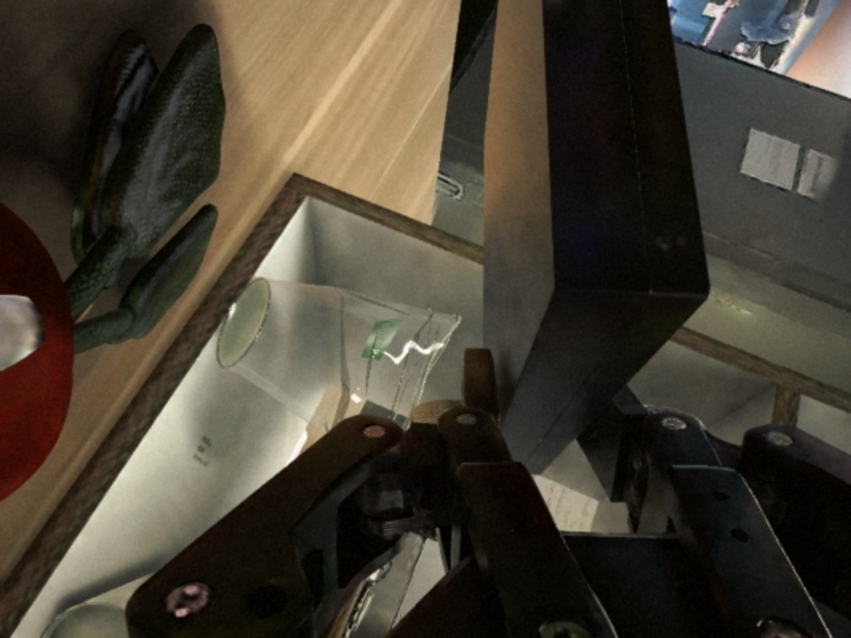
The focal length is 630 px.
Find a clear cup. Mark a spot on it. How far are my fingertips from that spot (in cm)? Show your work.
Where the fingertips would meet: at (530, 383), depth ≈ 17.2 cm
Clear cup: at (394, 351), depth ≈ 31.6 cm
Ahead = object depth - fingertip depth = 31.6 - 17.2 = 14.4 cm
Right of the fingertips ≈ -4.4 cm
Down from the fingertips ≈ -0.1 cm
Straight-line distance = √(ahead² + right² + down²) = √(14.4² + (-4.4)² + (-0.1)²) = 15.1 cm
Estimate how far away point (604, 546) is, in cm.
9.6
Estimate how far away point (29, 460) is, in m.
0.127
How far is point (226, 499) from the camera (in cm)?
46.0
